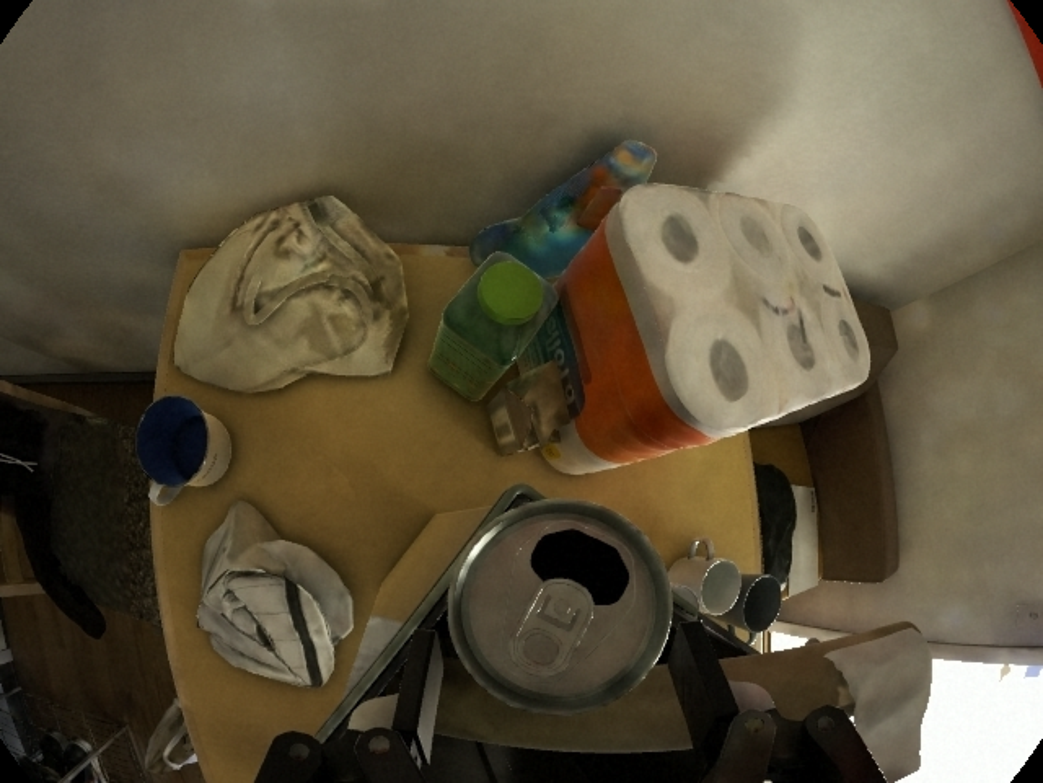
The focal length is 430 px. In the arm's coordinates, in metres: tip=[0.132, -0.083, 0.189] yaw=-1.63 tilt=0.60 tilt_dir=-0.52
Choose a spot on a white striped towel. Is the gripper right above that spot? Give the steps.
White striped towel: pixel (305, 607)
Spot straight below the gripper: (489, 580)
Error right in the picture ≈ -0.145 m
Error up in the picture ≈ -0.079 m
Picture right, in the arm's axes = (cos(yaw), sin(yaw)) = (cos(-1.63), sin(-1.63)) = (-0.059, -0.998)
Picture up, in the arm's axes = (-sin(yaw), cos(yaw)) = (0.998, -0.059)
Move = error right × picture right + error up × picture up = -0.145 × (-0.059, -0.998) + (-0.079) × (0.998, -0.059) = (-0.070, 0.149) m
New position = tip + move = (0.132, -0.083) + (-0.070, 0.149) = (0.062, 0.066) m
Length of the move = √((-0.070)² + 0.149²) = 0.165 m
Lined up (within 0.02 m)? 0.165 ≥ 0.02, so no
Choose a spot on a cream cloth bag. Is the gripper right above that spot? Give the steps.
Cream cloth bag: pixel (281, 287)
Spot straight below the gripper: (489, 580)
Error right in the picture ≈ -0.192 m
Error up in the picture ≈ 0.254 m
Picture right, in the arm's axes = (cos(yaw), sin(yaw)) = (cos(-1.63), sin(-1.63)) = (-0.059, -0.998)
Picture up, in the arm's axes = (-sin(yaw), cos(yaw)) = (0.998, -0.059)
Move = error right × picture right + error up × picture up = -0.192 × (-0.059, -0.998) + 0.254 × (0.998, -0.059) = (0.265, 0.177) m
New position = tip + move = (0.132, -0.083) + (0.265, 0.177) = (0.397, 0.094) m
Length of the move = √(0.265² + 0.177²) = 0.319 m
Lined up (within 0.02 m)? 0.319 ≥ 0.02, so no
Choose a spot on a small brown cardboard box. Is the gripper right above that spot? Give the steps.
Small brown cardboard box: pixel (519, 411)
Spot straight below the gripper: (489, 580)
Error right in the picture ≈ 0.067 m
Error up in the picture ≈ 0.131 m
Picture right, in the arm's axes = (cos(yaw), sin(yaw)) = (cos(-1.63), sin(-1.63)) = (-0.059, -0.998)
Picture up, in the arm's axes = (-sin(yaw), cos(yaw)) = (0.998, -0.059)
Move = error right × picture right + error up × picture up = 0.067 × (-0.059, -0.998) + 0.131 × (0.998, -0.059) = (0.127, -0.075) m
New position = tip + move = (0.132, -0.083) + (0.127, -0.075) = (0.259, -0.158) m
Length of the move = √(0.127² + (-0.075)²) = 0.147 m
Lined up (within 0.02 m)? 0.147 ≥ 0.02, so no
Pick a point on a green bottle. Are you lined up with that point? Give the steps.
Green bottle: pixel (460, 345)
Spot straight below the gripper: (489, 580)
Error right in the picture ≈ 0.004 m
Error up in the picture ≈ 0.188 m
Picture right, in the arm's axes = (cos(yaw), sin(yaw)) = (cos(-1.63), sin(-1.63)) = (-0.059, -0.998)
Picture up, in the arm's axes = (-sin(yaw), cos(yaw)) = (0.998, -0.059)
Move = error right × picture right + error up × picture up = 0.004 × (-0.059, -0.998) + 0.188 × (0.998, -0.059) = (0.187, -0.015) m
New position = tip + move = (0.132, -0.083) + (0.187, -0.015) = (0.319, -0.098) m
Length of the move = √(0.187² + (-0.015)²) = 0.188 m
Lined up (within 0.02 m)? 0.188 ≥ 0.02, so no
